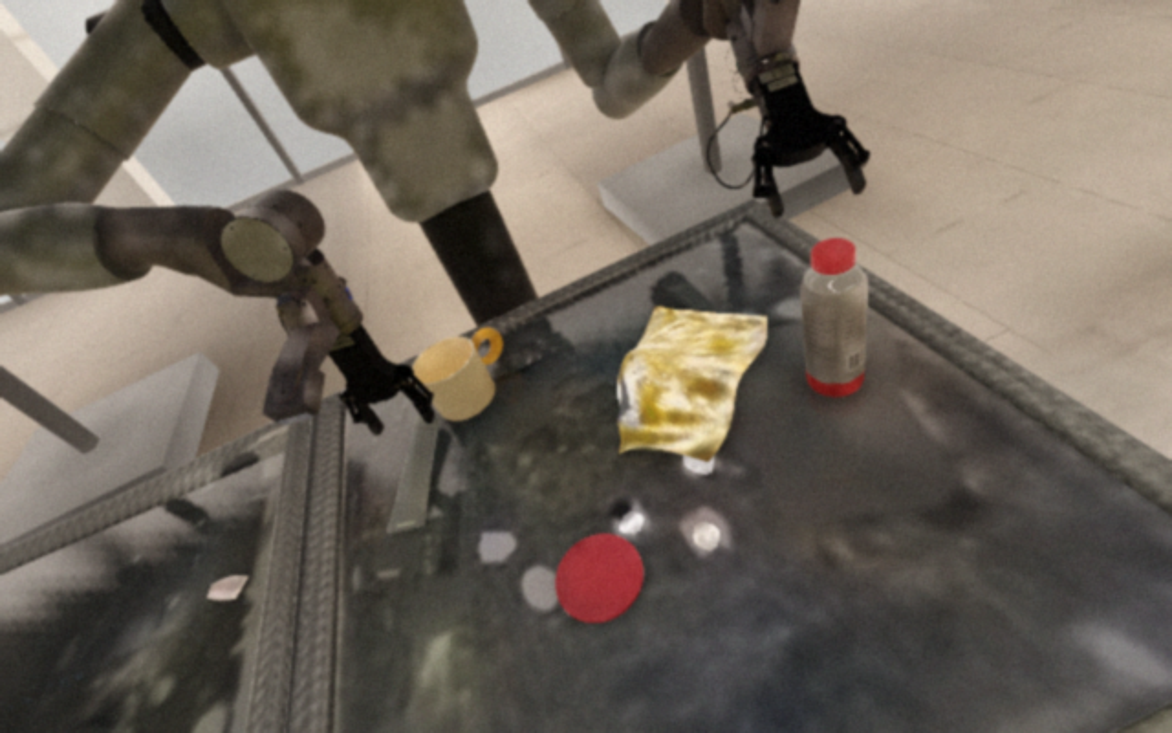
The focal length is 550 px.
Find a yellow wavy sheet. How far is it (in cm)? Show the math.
Location: (658, 415)
Opposite edges: (619, 376), (735, 388)
Size in the image = √((735 - 619)² + (388 - 376)²) = 117 px
Physical size ≈ 14.8 cm
Distance = focal length × physical size / size in the image = 550 × 14.8 / 117 = 69.6 cm
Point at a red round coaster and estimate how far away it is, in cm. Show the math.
Location: (607, 592)
Opposite edges: (555, 578), (642, 578)
Size in the image = 642 - 555 = 87 px
Physical size ≈ 8.9 cm
Distance = focal length × physical size / size in the image = 550 × 8.9 / 87 = 56.3 cm
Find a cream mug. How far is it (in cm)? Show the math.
Location: (467, 391)
Opposite edges: (447, 338), (488, 404)
Size in the image = √((488 - 447)² + (404 - 338)²) = 78 px
Physical size ≈ 11.2 cm
Distance = focal length × physical size / size in the image = 550 × 11.2 / 78 = 79.0 cm
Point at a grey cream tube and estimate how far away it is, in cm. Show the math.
Location: (420, 451)
Opposite edges: (404, 529), (431, 427)
Size in the image = √((431 - 404)² + (529 - 427)²) = 106 px
Physical size ≈ 13.7 cm
Distance = focal length × physical size / size in the image = 550 × 13.7 / 106 = 71.1 cm
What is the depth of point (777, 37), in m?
0.538
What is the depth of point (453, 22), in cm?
68.8
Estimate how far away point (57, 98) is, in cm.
59.2
